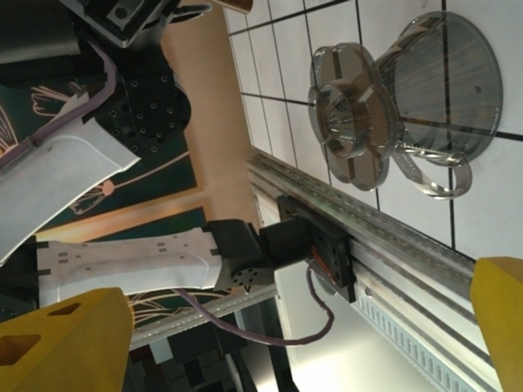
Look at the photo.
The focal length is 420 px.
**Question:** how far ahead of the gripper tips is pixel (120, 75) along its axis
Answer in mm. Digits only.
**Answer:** 223

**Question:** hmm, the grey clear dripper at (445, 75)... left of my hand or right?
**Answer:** right

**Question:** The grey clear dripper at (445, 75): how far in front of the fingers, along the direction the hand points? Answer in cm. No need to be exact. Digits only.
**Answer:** 17

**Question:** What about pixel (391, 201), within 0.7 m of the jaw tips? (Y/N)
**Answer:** Y

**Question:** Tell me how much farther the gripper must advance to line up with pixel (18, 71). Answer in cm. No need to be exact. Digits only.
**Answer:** 21

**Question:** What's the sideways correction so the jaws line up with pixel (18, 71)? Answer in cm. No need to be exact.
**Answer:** left: 17

